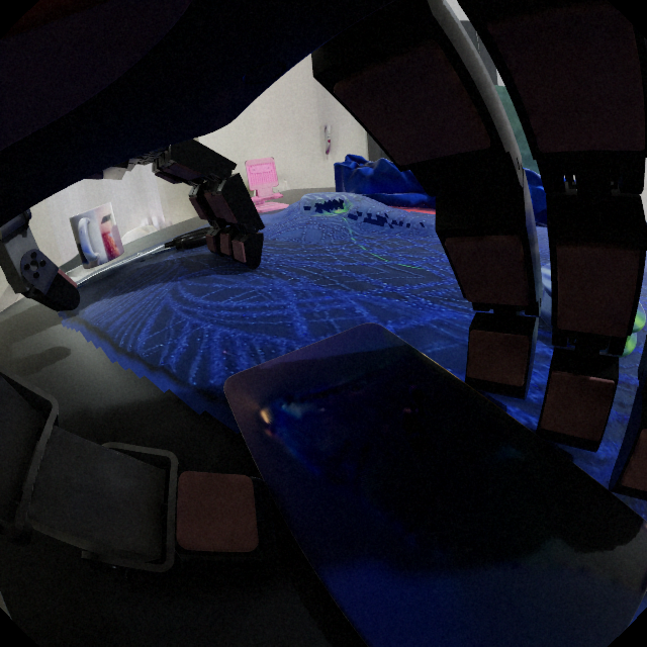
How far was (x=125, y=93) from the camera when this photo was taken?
0.67 inches

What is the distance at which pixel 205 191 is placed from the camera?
0.26 metres

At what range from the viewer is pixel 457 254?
8.2cm

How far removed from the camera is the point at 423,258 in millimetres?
260

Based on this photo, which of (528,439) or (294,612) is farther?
(528,439)

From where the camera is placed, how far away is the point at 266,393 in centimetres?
11.4

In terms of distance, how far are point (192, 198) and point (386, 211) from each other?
0.731 ft

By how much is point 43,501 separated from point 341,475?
82mm

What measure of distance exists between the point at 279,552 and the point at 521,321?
0.11m

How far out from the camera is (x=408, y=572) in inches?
2.07

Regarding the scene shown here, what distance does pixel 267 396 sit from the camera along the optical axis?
113 mm

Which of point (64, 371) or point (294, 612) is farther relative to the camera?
point (64, 371)

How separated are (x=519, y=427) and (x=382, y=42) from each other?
115 millimetres

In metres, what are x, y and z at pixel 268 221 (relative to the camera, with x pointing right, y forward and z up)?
(-0.090, 0.460, 0.166)

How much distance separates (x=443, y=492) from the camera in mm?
71

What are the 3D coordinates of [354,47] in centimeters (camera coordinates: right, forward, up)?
(0.6, 3.7, 5.1)
